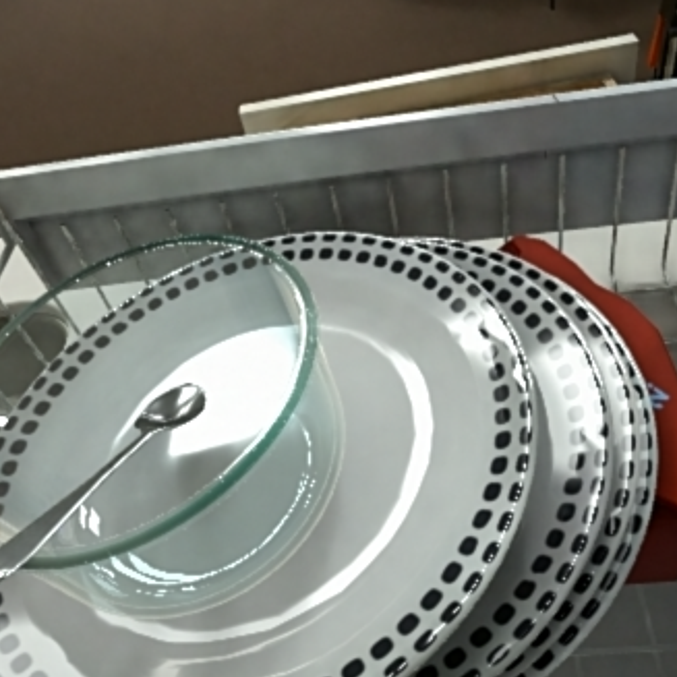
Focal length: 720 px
### Tell me if the spoon located at x=174, y=406 is nearer to the camera than 200 mm. Return a boolean.
False

### Pixel x=601, y=584 is how far from the camera?
262 mm.

### Of the two, pixel x=156, y=402 and pixel x=535, y=539, which is closest to the camera?
Pixel x=535, y=539.

### Pick the farther one: pixel x=290, y=620 or pixel x=607, y=313.
Pixel x=607, y=313.

